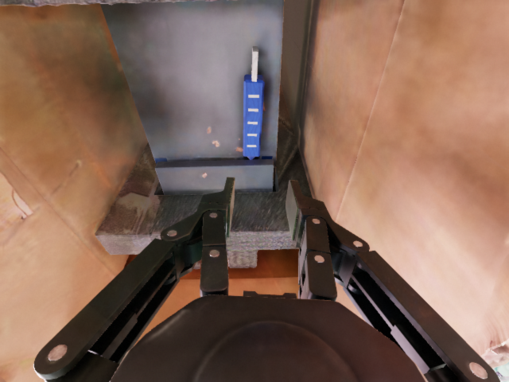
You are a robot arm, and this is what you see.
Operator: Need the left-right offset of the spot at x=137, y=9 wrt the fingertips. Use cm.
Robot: left: 11.0 cm
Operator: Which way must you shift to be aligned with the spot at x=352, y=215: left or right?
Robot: right
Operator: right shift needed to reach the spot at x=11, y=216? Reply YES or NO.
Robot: NO
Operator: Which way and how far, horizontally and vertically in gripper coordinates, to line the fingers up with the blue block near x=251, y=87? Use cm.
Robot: left: 0.7 cm and up: 5.4 cm
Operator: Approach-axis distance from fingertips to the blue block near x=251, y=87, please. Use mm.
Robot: 120 mm
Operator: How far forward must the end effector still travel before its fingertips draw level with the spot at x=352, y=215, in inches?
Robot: 1.0 in
